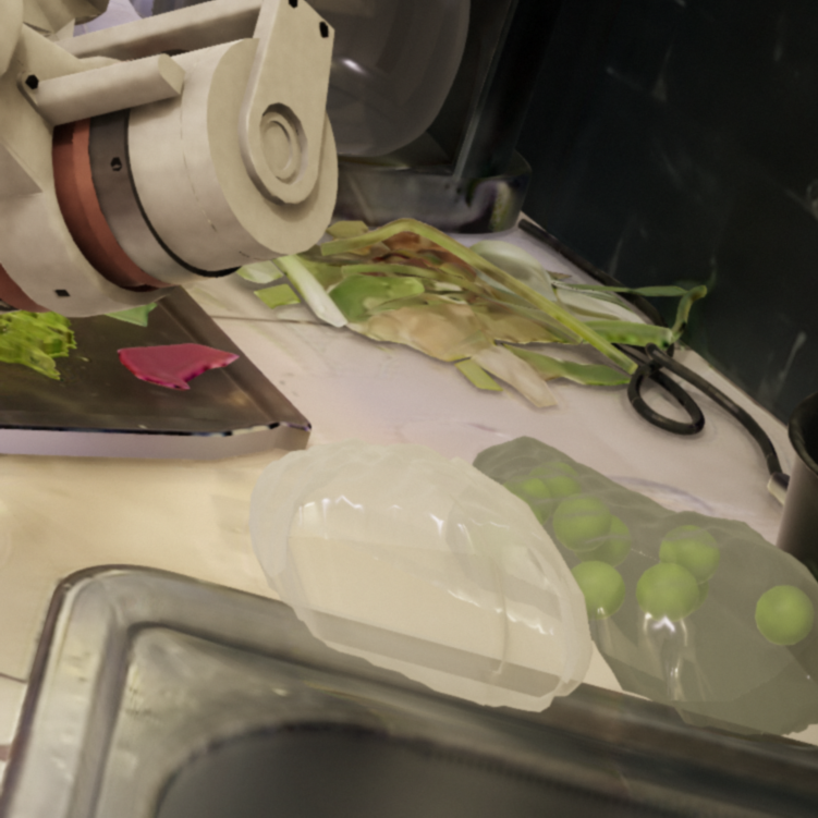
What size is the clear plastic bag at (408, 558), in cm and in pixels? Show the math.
Real size ≈ 14.8 cm
Edges: (251, 494), (590, 632)
Size in the image = √((590 − 251)² + (632 − 494)²) = 366 px
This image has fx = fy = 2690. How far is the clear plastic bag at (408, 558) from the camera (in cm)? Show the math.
Distance = focal length × real size / size in the image = 2690 × 14.8 / 366 = 108.8 cm
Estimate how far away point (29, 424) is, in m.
1.093
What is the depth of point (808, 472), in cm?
113.1
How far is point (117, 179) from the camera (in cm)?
78.2
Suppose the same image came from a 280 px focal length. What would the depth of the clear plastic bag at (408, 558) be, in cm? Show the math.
Distance = focal length × real size / size in the image = 280 × 14.8 / 366 = 11.3 cm
